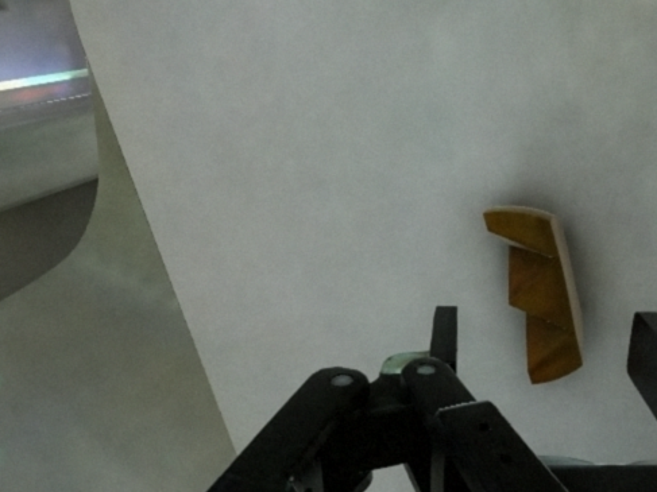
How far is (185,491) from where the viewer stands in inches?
21.52

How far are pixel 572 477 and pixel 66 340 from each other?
675 mm

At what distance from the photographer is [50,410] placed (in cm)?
60.9

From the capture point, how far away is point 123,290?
28.76 inches

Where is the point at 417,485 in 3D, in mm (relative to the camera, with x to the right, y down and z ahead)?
(22, 54, 113)

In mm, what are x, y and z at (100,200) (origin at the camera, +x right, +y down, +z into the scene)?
(-258, -49, 759)

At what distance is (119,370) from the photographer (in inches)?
25.53

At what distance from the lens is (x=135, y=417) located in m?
0.605

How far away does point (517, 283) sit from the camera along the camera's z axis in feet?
0.610

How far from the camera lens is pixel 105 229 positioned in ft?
2.496

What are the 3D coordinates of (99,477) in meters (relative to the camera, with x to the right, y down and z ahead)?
(-0.200, 0.228, 0.557)

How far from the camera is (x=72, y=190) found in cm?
87.6

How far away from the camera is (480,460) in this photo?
3.15 inches
